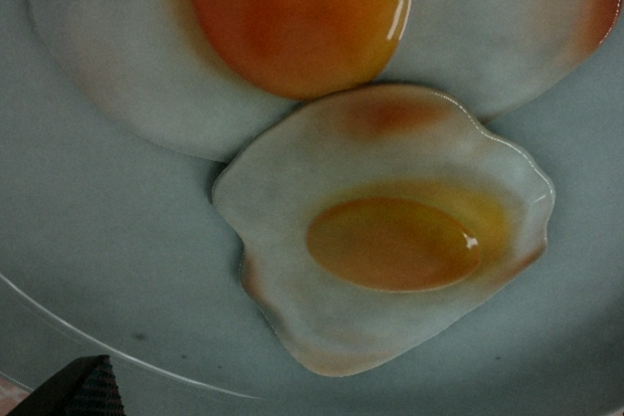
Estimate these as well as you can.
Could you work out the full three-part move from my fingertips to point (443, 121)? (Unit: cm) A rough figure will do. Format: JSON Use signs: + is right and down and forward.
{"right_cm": 1, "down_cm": -4, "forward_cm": 2}

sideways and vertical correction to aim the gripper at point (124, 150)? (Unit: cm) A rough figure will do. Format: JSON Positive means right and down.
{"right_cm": -5, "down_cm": -3}

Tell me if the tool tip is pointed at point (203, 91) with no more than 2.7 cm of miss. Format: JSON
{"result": false}

